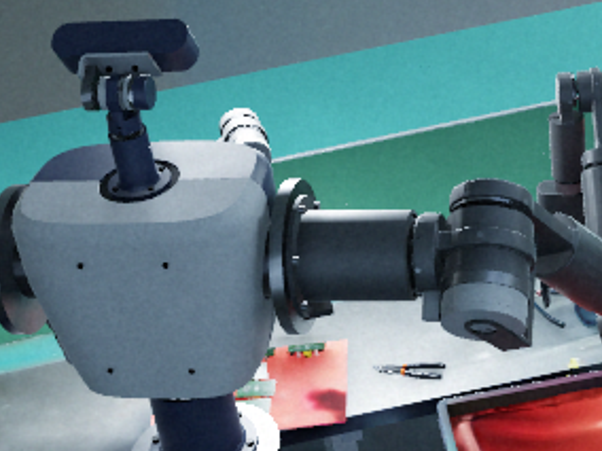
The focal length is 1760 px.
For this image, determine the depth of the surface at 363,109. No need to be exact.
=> 3.3 metres
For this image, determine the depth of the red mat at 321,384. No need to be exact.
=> 2.6 metres
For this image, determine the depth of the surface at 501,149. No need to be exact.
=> 3.1 metres
